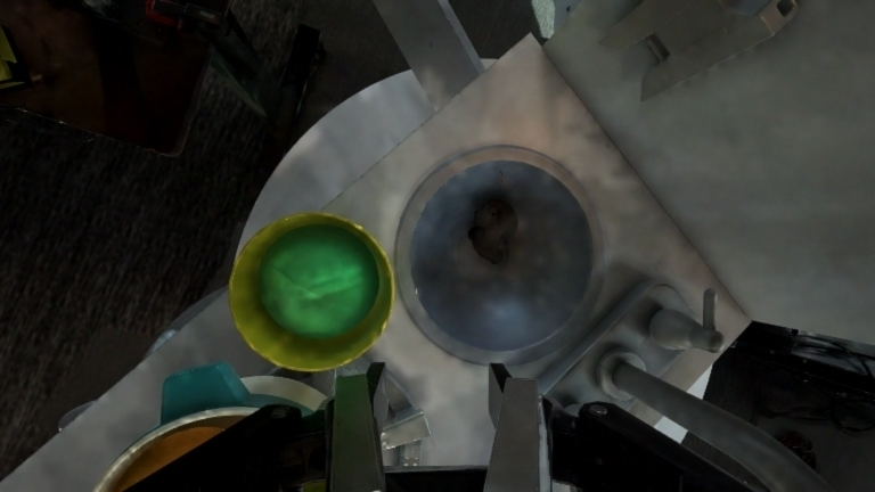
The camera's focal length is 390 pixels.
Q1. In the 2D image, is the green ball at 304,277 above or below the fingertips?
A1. above

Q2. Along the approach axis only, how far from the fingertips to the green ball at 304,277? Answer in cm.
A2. 1.7

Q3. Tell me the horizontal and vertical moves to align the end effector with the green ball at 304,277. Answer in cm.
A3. left: 6.3 and up: 4.4

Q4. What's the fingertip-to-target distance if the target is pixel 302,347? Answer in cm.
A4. 8.2

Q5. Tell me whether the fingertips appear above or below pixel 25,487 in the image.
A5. above

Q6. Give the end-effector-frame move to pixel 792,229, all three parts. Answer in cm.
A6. right: 21.3, up: 6.7 and forward: 6.7

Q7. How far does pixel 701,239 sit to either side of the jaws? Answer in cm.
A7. right: 20.7

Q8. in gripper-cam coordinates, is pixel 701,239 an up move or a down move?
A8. up

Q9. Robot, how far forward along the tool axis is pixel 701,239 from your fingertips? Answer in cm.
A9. 13.8

